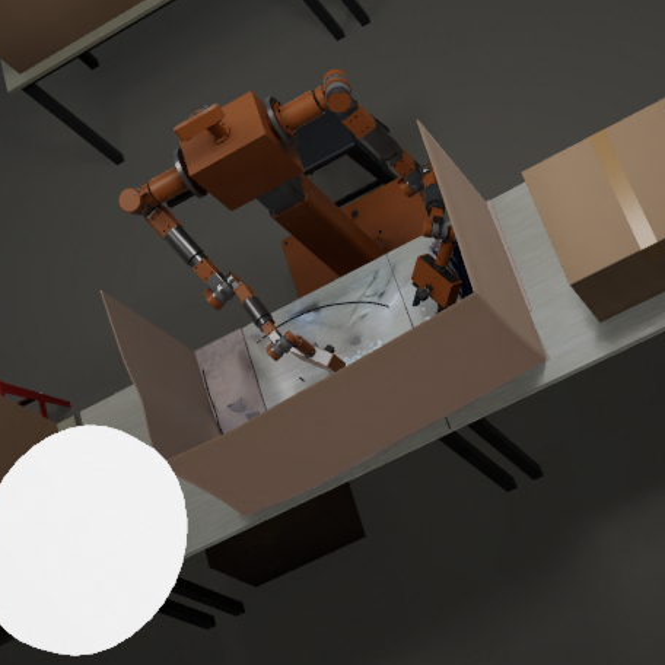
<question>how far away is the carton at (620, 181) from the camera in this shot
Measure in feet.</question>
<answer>Roughly 14 ft</answer>
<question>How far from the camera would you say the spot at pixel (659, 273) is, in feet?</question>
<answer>Roughly 14 ft</answer>
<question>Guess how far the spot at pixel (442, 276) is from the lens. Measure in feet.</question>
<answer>Roughly 14 ft</answer>
